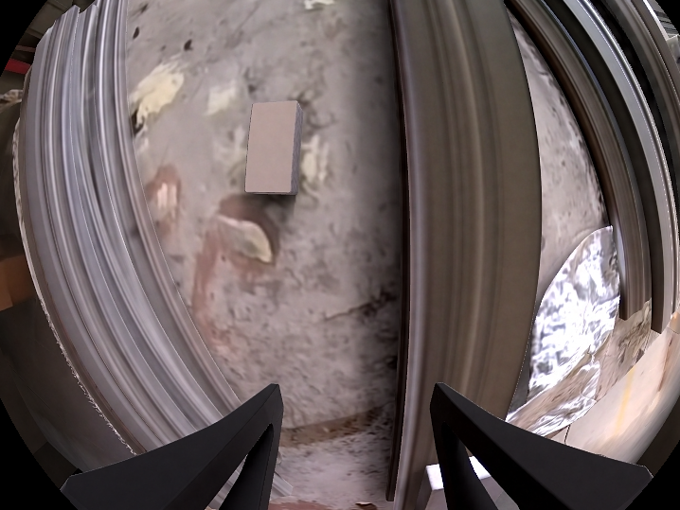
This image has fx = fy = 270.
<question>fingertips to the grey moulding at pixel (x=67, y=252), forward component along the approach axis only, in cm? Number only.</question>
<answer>4.7</answer>
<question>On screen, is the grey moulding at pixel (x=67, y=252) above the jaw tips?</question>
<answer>yes</answer>
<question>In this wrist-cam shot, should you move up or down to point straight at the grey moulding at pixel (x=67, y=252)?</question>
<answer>up</answer>
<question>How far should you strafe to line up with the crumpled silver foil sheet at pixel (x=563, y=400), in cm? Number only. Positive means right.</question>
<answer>23.2</answer>
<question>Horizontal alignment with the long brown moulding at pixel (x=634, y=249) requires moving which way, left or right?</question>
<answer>right</answer>
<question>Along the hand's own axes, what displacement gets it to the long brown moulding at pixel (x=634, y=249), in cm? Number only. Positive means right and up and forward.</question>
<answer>(28.1, 2.9, 8.3)</answer>
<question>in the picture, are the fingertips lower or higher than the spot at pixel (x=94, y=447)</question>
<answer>higher</answer>
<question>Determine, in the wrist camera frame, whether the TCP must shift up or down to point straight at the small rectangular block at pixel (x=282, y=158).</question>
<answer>up</answer>
